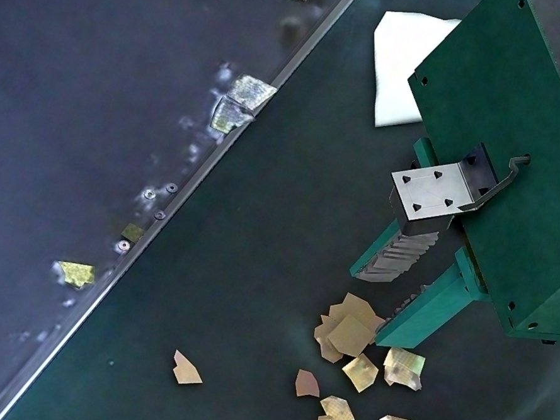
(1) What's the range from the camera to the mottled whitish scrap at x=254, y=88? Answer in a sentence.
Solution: It's 142 cm away.
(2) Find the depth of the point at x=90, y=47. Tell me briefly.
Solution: 141 cm or so.
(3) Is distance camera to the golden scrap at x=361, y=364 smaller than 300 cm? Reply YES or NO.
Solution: YES
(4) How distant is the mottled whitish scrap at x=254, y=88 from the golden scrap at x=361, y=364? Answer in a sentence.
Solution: That's roughly 16 cm.
